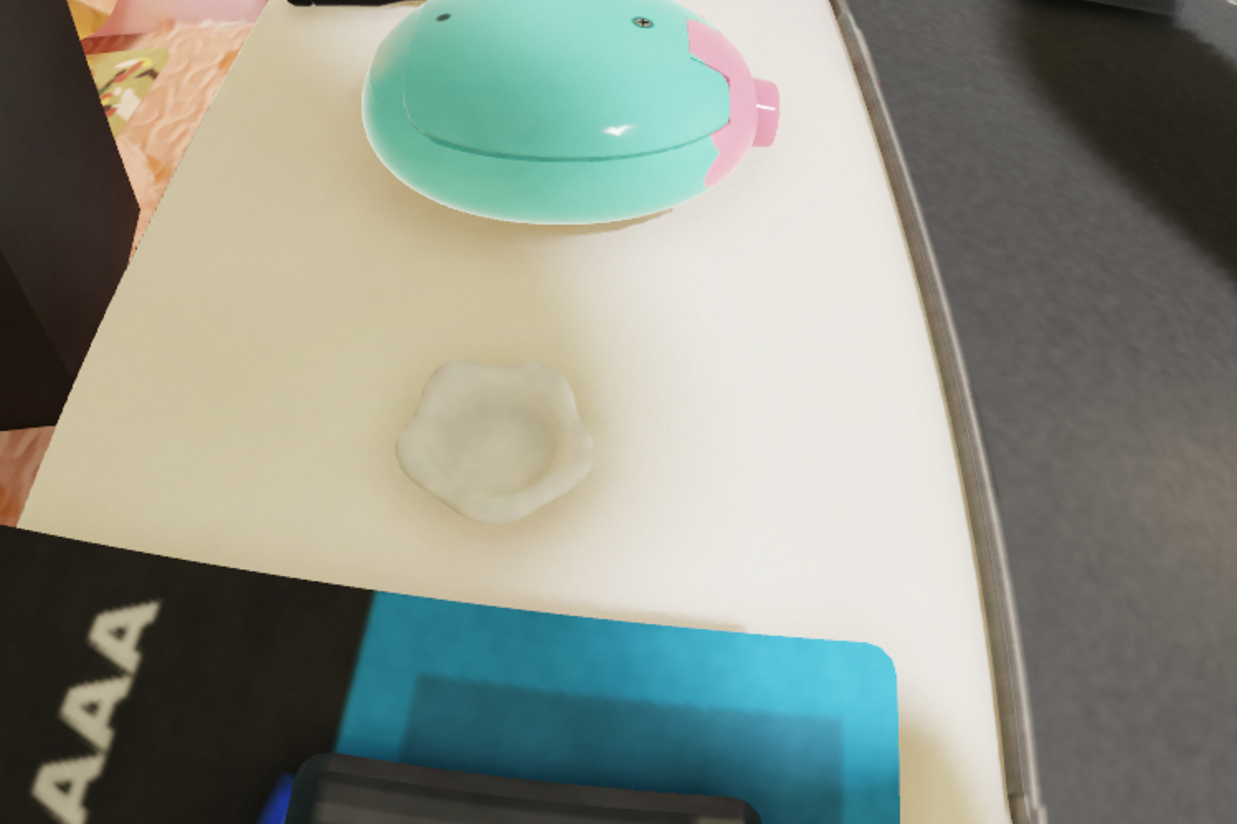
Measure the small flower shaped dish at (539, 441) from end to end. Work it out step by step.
Actual size ≈ 2.8 cm
Endpoints: (421, 396), (581, 480)
Size in the image = √((581 - 421)² + (480 - 396)²) = 181 px
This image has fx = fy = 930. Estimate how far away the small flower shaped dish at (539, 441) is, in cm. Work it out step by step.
Depth = focal length × actual size / size in the image = 930 × 2.8 / 181 = 14.4 cm
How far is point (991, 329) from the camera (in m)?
0.160
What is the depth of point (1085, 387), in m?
0.152
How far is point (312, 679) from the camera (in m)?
0.101
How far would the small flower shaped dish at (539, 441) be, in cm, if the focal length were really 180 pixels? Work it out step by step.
Depth = focal length × actual size / size in the image = 180 × 2.8 / 181 = 2.8 cm
